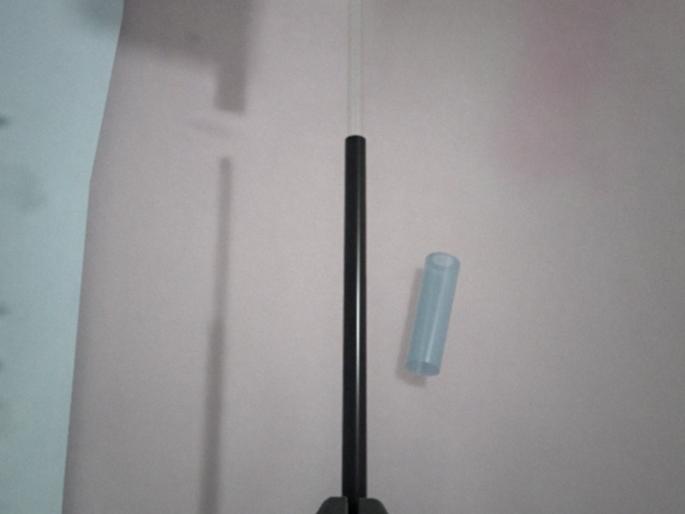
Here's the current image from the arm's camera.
The black ink refill at [354, 168] has a depth from the camera of 129 mm.
The spot at [345, 95] has a depth from the camera of 226 mm.
The spot at [621, 345] has a depth from the camera of 228 mm.
The light blue cylinder at [429, 301] has a depth from the camera of 194 mm.
The spot at [594, 131] has a depth from the camera of 265 mm.
The spot at [429, 33] has a depth from the camera of 253 mm.
